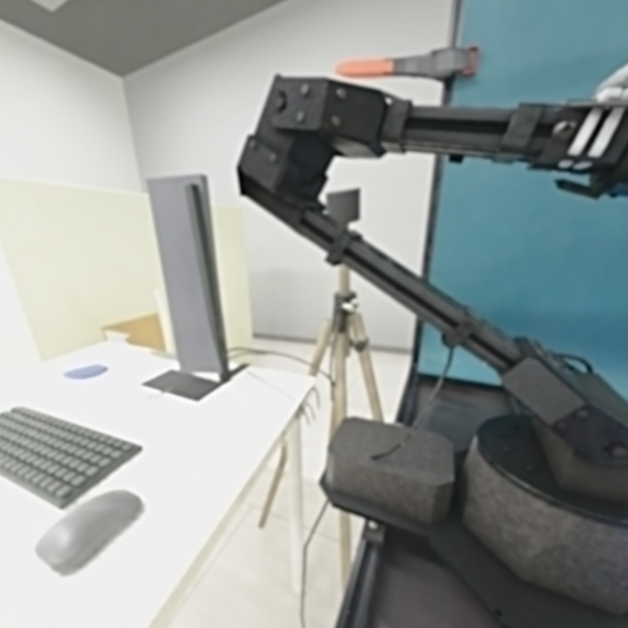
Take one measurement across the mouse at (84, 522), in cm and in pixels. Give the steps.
Physical size ~ 5.1 cm
Edges: (72, 508), (101, 542)
Apparent size = sqrt((101 - 72)**2 + (542 - 508)**2) = 45 px
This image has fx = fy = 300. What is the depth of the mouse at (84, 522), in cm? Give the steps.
Depth = focal length * physical size / apparent size = 300 * 5.1 / 45 = 34.0 cm
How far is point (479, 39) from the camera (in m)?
0.458
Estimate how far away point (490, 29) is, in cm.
45.0
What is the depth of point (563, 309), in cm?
51.5
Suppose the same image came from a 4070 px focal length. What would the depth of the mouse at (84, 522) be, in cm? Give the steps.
Depth = focal length * physical size / apparent size = 4070 * 5.1 / 45 = 461.3 cm
